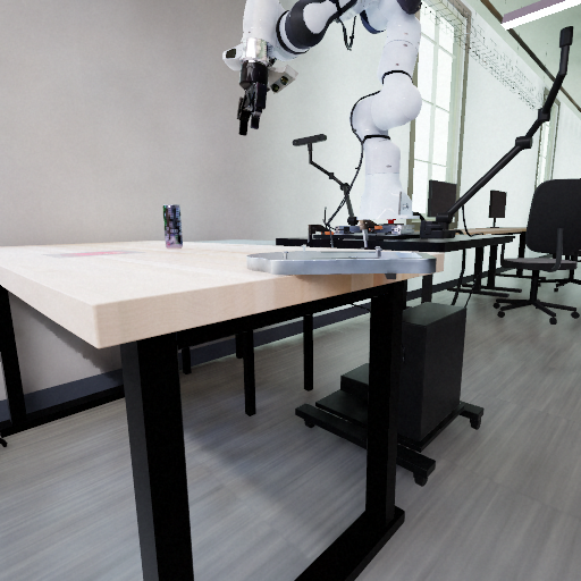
Looking at this photo, what's the depth of the spot at pixel (180, 275) (feet)? Tell me briefly. Close to 1.7 ft.
Relative to the camera, is the spot at pixel (133, 235) nearer than the spot at pixel (133, 499)? no
Does the spot at pixel (195, 92) lie beyond 4 ft of the camera? yes
How far off is the spot at pixel (270, 98) from whoever took this picture (feet)? Tell me briefly. I'd say 7.6 ft.
Checking: how far is the spot at pixel (329, 18) from my camera right now (feet)? Tell me briefly. About 3.1 ft.
the depth at the spot at pixel (276, 363) (feet)? Tell me briefly. 7.1 ft, roughly.
